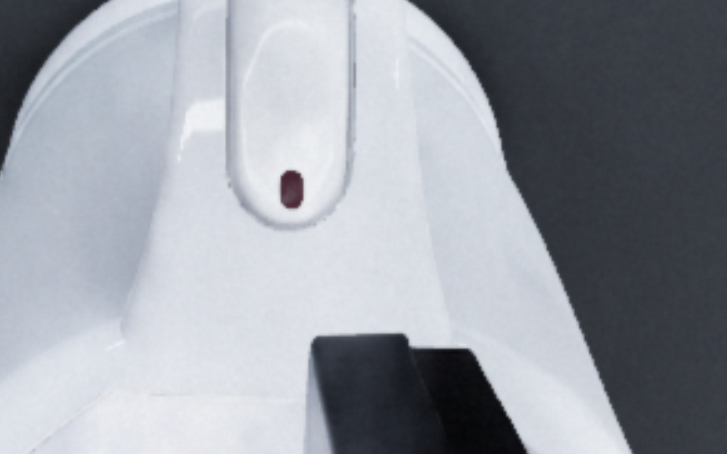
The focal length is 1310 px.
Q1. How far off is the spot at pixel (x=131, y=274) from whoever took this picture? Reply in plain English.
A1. Roughly 194 mm.

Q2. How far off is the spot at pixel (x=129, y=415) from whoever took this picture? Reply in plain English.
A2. Roughly 185 mm.

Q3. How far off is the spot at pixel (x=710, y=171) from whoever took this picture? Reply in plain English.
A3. Roughly 379 mm.

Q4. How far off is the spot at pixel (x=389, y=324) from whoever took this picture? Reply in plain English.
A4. Roughly 184 mm.

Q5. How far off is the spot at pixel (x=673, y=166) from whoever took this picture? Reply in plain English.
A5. Roughly 377 mm.

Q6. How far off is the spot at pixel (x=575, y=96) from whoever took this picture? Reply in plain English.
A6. Roughly 365 mm.

